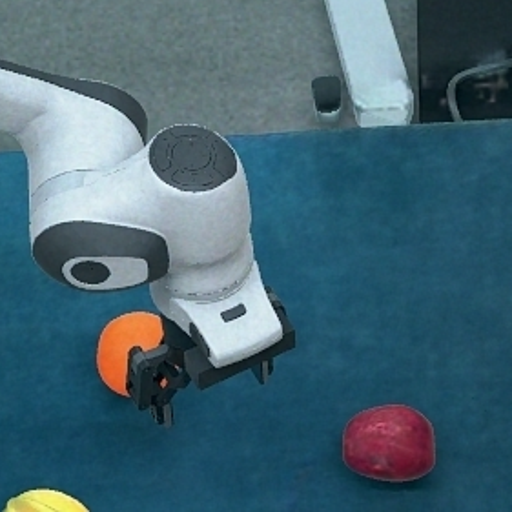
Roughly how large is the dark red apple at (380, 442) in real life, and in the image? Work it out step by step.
True size: about 8.1 cm
Edge pixels: (342, 442), (433, 442)
Apparent size = 433 - 342 = 91 px
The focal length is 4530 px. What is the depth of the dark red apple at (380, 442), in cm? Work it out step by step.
Depth = focal length * true size / apparent size = 4530 * 8.1 / 91 = 403.2 cm
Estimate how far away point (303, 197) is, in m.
4.294
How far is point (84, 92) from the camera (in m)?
3.705
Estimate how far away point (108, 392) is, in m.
4.167
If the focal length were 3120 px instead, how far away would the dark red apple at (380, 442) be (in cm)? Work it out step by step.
Depth = focal length * true size / apparent size = 3120 * 8.1 / 91 = 277.7 cm
